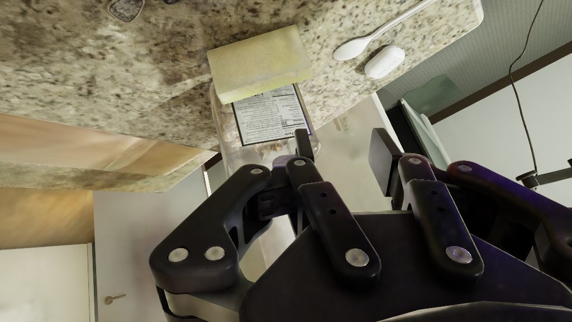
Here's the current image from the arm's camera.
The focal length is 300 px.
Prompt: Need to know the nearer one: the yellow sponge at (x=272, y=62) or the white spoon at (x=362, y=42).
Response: the yellow sponge

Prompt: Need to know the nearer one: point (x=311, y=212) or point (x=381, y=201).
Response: point (x=311, y=212)

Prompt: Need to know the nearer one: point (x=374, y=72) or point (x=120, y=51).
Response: point (x=120, y=51)

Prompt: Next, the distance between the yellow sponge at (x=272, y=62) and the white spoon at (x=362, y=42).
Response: 5.9 inches

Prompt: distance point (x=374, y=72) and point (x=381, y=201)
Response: 54.2 inches

